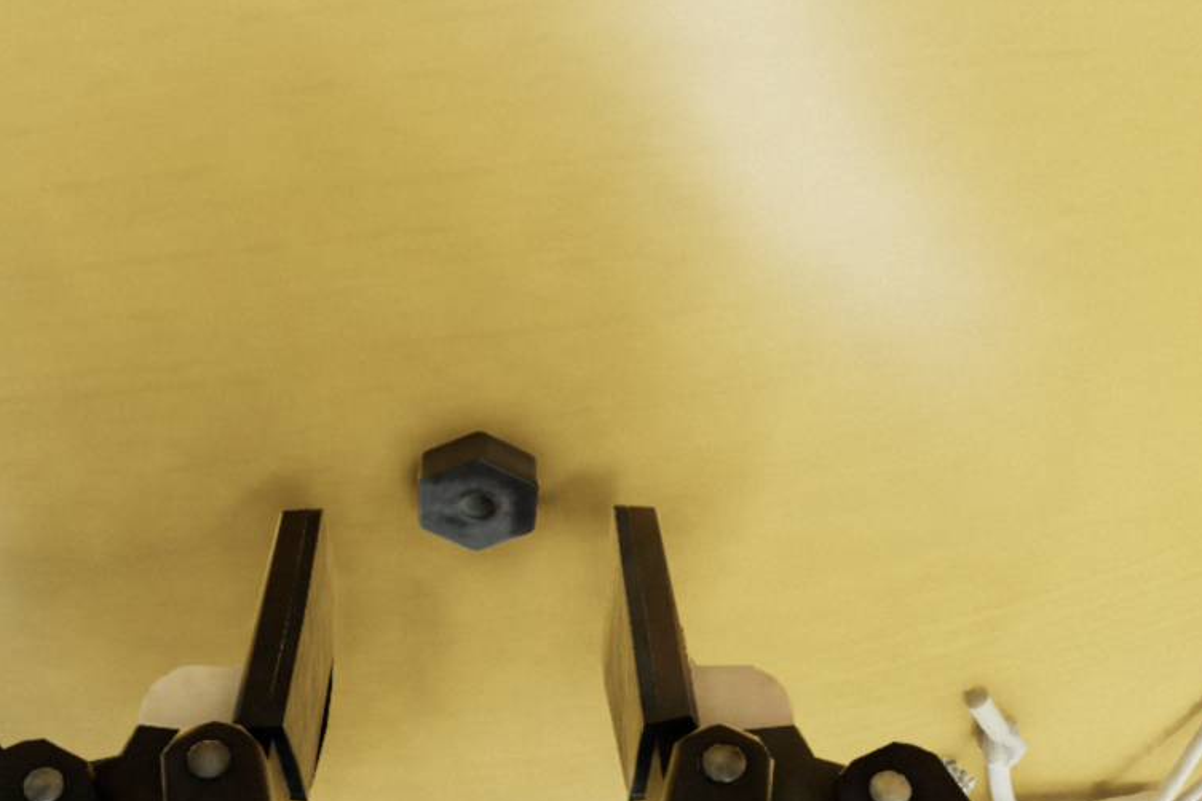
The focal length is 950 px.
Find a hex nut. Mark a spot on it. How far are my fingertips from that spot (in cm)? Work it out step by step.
Where the fingertips would meet: pixel (468, 546), depth ≈ 13.7 cm
Hex nut: pixel (476, 501), depth ≈ 14.2 cm
Forward = object depth - fingertip depth = 14.2 - 13.7 = 0.5 cm
Right of the fingertips ≈ 0.1 cm
Down from the fingertips ≈ -0.6 cm
Straight-line distance = √(forward² + right² + down²) = √(0.5² + 0.1² + (-0.6)²) = 0.8 cm
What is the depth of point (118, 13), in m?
0.105
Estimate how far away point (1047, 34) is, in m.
0.105
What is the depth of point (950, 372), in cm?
13.3
